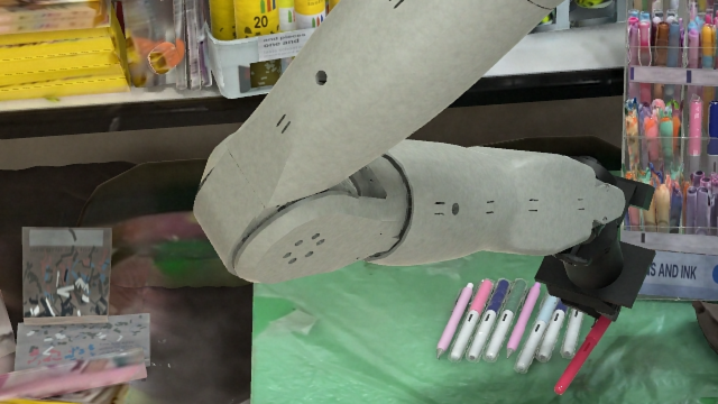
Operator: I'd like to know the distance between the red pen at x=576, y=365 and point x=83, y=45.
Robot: Estimated: 0.69 m.
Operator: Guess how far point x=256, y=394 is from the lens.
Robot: It's about 2.32 m away.
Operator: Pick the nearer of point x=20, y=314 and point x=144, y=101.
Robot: Going with point x=144, y=101.
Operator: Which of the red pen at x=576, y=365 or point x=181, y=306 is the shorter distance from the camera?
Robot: The closer one is the red pen at x=576, y=365.
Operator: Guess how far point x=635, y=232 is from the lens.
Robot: I'd say 2.38 m.
